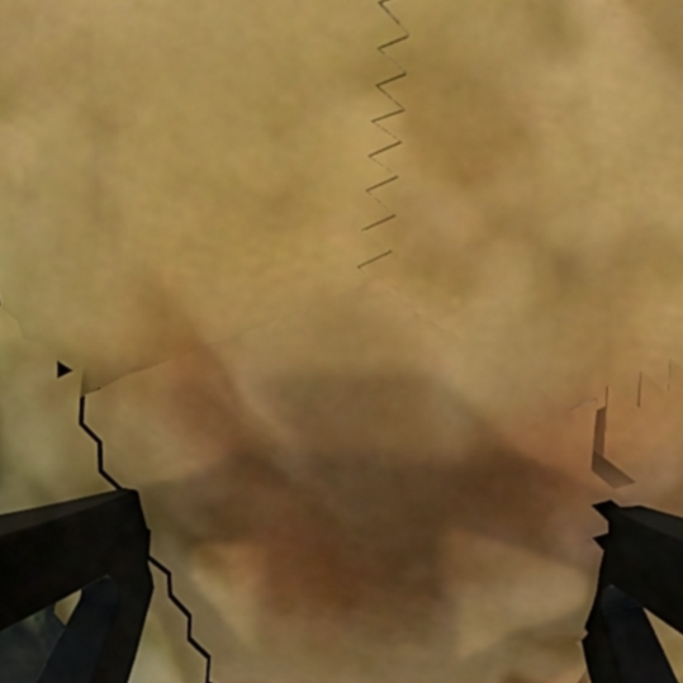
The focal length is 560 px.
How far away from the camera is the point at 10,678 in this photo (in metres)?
0.069

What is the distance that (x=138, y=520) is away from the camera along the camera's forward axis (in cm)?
7.4

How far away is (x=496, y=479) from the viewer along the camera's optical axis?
0.067m

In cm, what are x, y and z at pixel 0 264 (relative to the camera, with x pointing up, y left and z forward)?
(0.9, 4.8, 6.7)

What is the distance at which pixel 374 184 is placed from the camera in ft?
0.199

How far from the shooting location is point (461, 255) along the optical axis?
6.3 centimetres

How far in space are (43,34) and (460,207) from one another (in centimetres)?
5.8

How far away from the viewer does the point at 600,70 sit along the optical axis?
0.197 ft

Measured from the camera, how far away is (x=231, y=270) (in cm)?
6.2

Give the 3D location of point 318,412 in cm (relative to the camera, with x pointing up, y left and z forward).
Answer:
(-0.8, 0.3, 6.2)

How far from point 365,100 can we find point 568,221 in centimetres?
3.0

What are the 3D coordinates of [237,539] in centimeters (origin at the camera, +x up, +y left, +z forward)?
(-2.8, 1.5, 7.5)

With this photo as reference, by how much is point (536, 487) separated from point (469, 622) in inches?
0.84

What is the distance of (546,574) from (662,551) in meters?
0.020

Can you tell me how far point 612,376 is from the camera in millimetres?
65

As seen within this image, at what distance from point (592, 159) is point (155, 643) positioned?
0.098 m

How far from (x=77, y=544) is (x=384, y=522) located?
3.7cm

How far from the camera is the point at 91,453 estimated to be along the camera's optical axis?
7.4 cm
